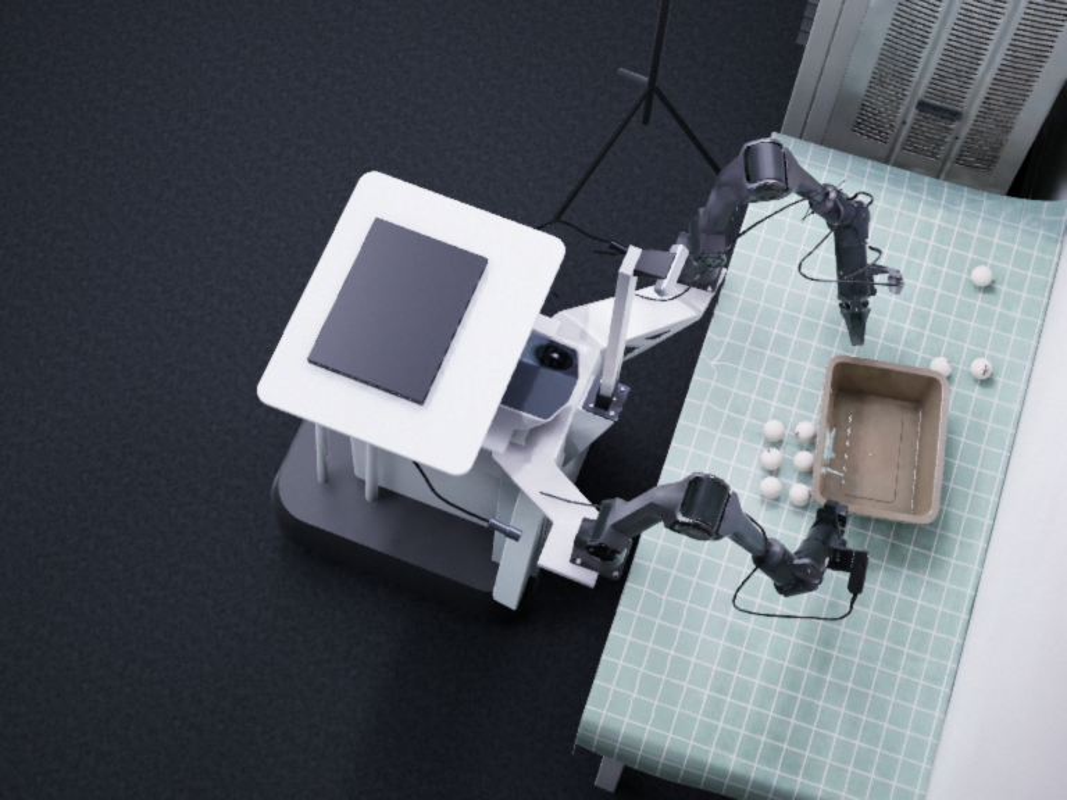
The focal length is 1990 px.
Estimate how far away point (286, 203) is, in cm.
468.9
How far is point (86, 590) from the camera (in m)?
4.297
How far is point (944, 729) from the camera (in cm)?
349.2
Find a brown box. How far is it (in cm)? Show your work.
Location: (880, 468)
Endpoints: (816, 432), (945, 447)
Span in pixels = √((945 - 816)² + (447 - 432)²) = 130 px
True span ≈ 23.6 cm
Depth = focal length · true span / span in pixels = 1990 · 23.6 / 130 = 361.3 cm
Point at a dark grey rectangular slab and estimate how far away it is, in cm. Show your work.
Location: (399, 347)
Endpoints: (341, 285), (454, 336)
Span in pixels = √((454 - 341)² + (336 - 285)²) = 124 px
True span ≈ 23.2 cm
Depth = focal length · true span / span in pixels = 1990 · 23.2 / 124 = 372.3 cm
